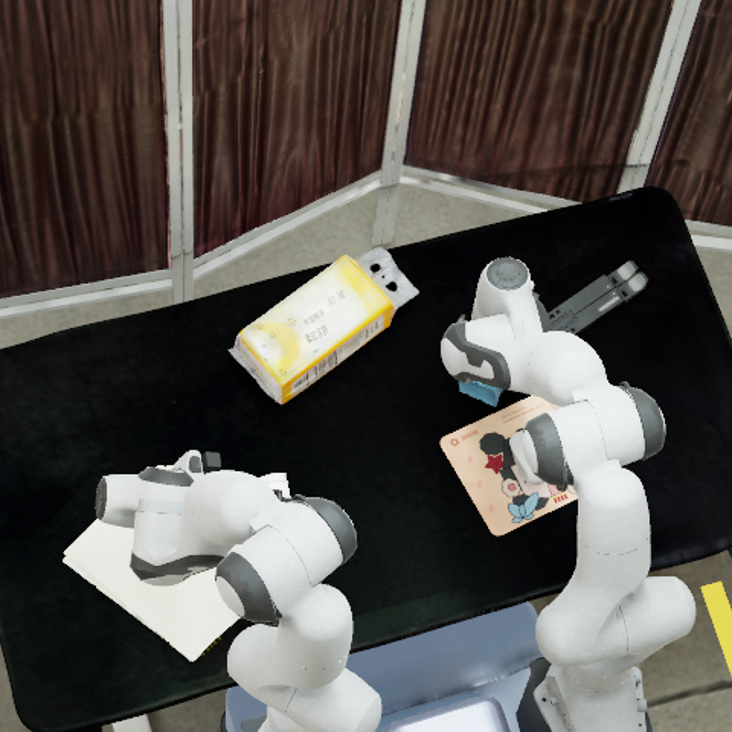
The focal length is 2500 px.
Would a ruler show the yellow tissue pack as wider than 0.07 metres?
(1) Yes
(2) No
1
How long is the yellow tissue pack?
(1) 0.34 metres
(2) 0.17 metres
1
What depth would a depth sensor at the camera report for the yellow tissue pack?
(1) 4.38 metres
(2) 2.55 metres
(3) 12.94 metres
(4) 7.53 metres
1
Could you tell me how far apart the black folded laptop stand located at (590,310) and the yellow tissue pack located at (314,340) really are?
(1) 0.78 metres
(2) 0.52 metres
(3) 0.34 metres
2
